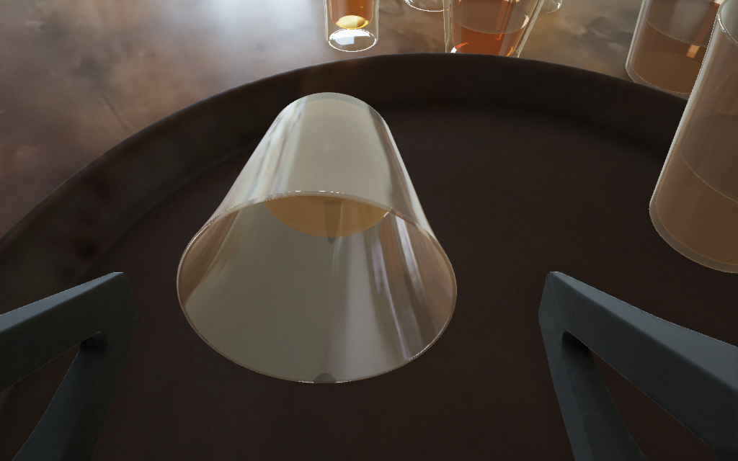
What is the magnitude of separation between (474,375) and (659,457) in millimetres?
58

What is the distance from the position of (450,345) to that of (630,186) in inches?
4.80

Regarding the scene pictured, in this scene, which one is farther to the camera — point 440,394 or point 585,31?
point 585,31

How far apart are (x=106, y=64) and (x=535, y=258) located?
26.3 cm

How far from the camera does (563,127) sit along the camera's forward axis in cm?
25.8

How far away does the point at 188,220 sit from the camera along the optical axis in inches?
8.38

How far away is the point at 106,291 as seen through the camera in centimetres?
11.0

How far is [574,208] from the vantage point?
0.725ft

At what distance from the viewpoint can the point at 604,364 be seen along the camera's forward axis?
17.3 cm

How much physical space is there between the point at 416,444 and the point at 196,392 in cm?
7.2

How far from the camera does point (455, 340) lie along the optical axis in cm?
17.8

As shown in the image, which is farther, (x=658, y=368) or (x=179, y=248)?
(x=179, y=248)

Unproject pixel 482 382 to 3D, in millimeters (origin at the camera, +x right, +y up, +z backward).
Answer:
(38, -51, -167)

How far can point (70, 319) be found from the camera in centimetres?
9.8

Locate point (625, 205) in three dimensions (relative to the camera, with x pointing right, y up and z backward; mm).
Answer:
(113, 11, -222)

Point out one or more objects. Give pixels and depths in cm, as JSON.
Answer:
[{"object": "plain glass", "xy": [331, 218], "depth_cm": 20.2}]

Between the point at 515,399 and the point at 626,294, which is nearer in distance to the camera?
the point at 515,399

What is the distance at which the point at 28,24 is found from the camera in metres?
0.325
